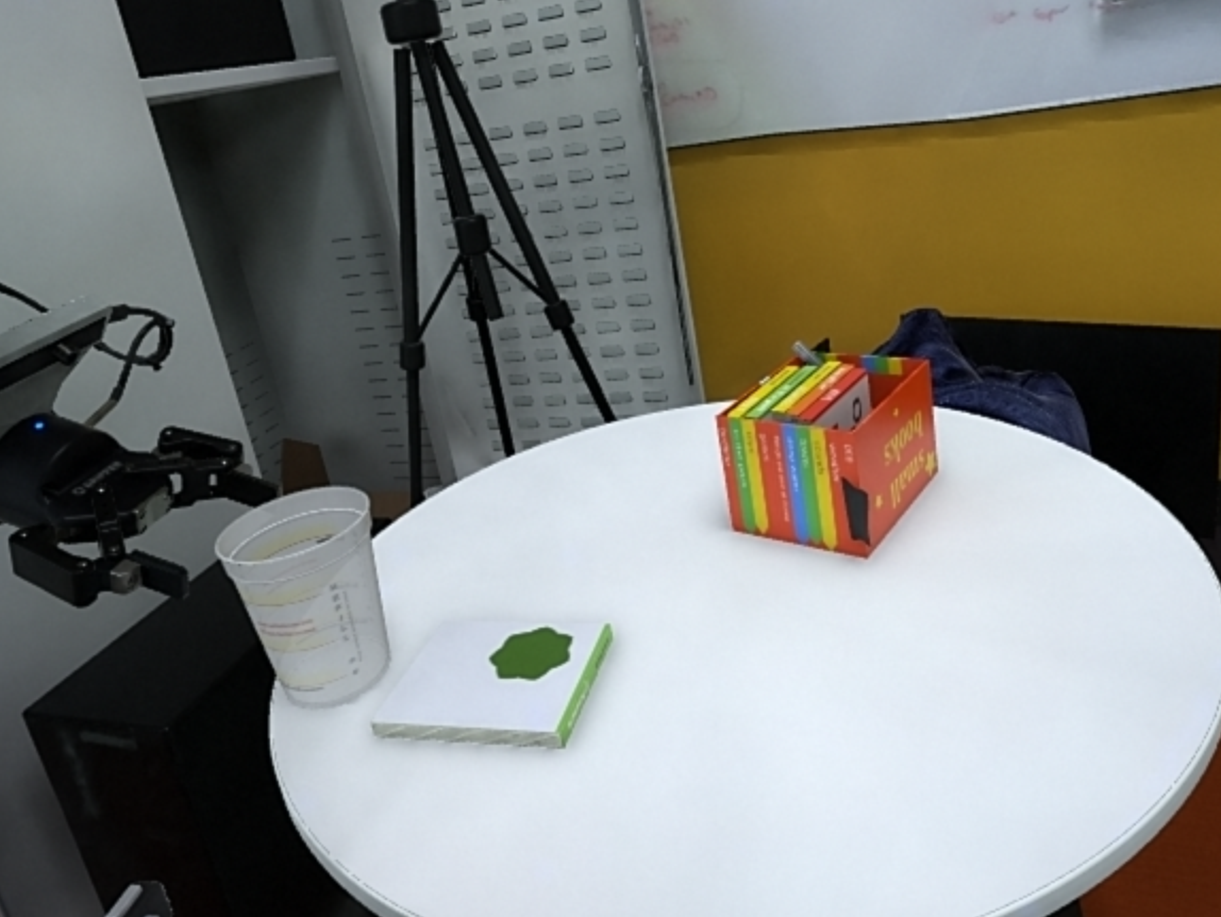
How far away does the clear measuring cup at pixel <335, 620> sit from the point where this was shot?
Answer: approximately 566 mm
